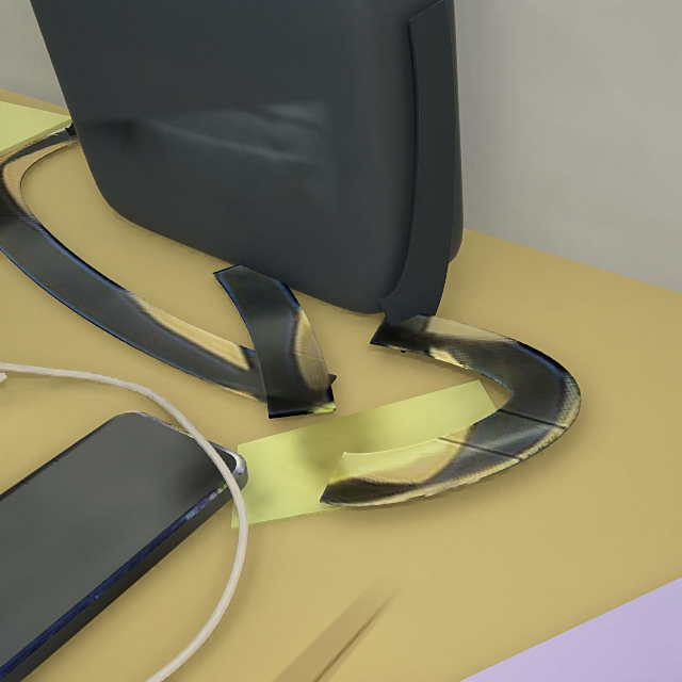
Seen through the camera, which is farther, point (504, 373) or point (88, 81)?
point (88, 81)

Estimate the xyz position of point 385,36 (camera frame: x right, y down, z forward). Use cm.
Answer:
(2.0, -13.8, 49.7)

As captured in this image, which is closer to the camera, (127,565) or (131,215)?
(127,565)

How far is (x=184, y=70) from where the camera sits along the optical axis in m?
0.570

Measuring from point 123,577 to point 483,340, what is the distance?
0.699 feet

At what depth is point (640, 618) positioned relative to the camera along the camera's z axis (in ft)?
1.361

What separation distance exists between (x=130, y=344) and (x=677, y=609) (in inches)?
12.04

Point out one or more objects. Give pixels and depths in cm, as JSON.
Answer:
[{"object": "black bag", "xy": [325, 211], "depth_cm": 55.4}]

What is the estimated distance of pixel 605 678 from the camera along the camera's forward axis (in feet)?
1.294

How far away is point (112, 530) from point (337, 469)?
0.322ft

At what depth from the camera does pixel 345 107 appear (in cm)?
51.1

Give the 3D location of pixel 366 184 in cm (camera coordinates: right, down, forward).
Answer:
(1.2, -7.5, 53.1)

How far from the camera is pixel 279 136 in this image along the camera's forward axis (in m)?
0.548

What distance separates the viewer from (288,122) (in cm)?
53.8

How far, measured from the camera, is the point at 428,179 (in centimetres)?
54.7

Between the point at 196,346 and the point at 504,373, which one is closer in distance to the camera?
the point at 504,373

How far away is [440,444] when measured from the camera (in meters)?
0.485

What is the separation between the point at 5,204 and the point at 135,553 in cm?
35.2
